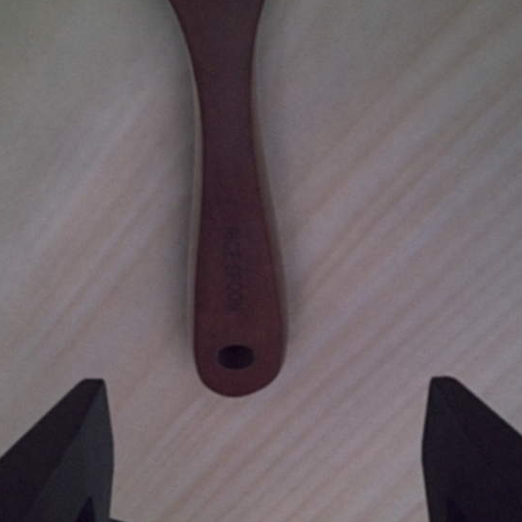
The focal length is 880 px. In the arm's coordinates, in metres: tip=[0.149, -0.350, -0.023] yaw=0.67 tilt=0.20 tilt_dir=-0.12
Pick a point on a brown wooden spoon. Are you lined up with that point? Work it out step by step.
Brown wooden spoon: at (238, 223)
Going straight down, the gripper lands at: (211, 137)
Gap right in the image ~ 0.005 m
Gap up in the image ~ -0.022 m
Image right, in the arm's axes = (cos(yaw), sin(yaw)) = (cos(0.67), sin(0.67)) = (0.784, 0.621)
Image up, in the arm's axes = (-sin(yaw), cos(yaw)) = (-0.621, 0.784)
Move = gap right * image right + gap up * image up = 0.005 * (0.784, 0.621) + (-0.022) * (-0.621, 0.784) = (0.018, -0.014) m
New position = tip + move = (0.149, -0.350) + (0.018, -0.014) = (0.167, -0.364) m
Length of the move = sqrt(0.018**2 + (-0.014)**2) = 0.023 m
Lined up (within 0.02 m)? 0.023 >= 0.02, so no
